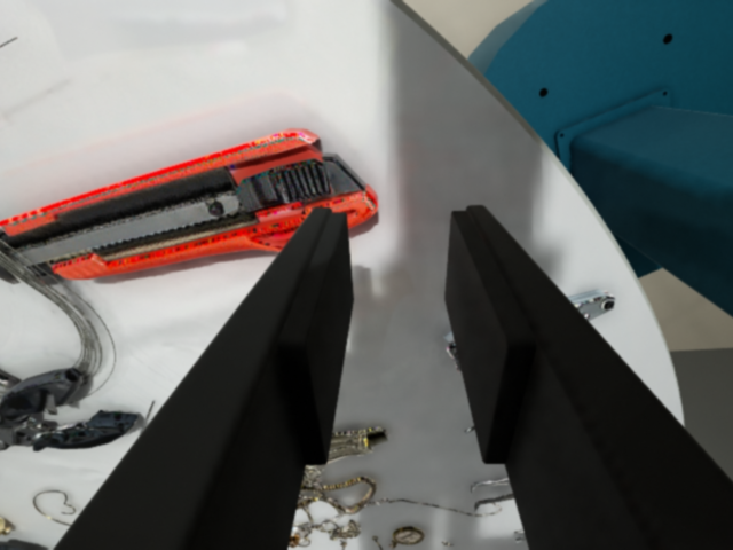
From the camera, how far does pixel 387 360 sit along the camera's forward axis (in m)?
0.18

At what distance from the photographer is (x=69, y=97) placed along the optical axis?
0.414ft

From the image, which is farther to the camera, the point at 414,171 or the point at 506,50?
the point at 506,50

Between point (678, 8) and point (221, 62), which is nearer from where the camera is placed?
point (221, 62)

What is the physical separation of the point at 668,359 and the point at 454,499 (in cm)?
16.6

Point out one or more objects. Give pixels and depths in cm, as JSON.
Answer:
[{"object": "large red utility knife", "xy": [204, 206], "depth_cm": 13.1}, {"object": "black handled pliers", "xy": [54, 383], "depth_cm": 18.3}, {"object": "gray wire coil", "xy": [1, 261], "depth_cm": 14.5}, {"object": "bracelet", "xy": [336, 487], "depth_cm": 23.5}]

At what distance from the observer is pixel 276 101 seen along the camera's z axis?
0.400ft

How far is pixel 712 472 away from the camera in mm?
22

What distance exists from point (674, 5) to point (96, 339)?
0.77 m

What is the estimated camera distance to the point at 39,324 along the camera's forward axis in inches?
7.05

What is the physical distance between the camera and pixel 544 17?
1.612 ft

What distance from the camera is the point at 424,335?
170 mm

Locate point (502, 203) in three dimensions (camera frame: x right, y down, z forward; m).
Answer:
(0.054, -0.029, 0.134)

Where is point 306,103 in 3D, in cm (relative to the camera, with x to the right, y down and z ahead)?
(-2.0, -5.9, 12.1)

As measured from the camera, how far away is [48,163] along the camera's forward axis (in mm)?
138

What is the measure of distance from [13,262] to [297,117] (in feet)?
0.41

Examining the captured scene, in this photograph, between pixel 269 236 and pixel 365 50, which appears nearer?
pixel 365 50

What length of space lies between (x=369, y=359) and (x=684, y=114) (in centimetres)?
58.3
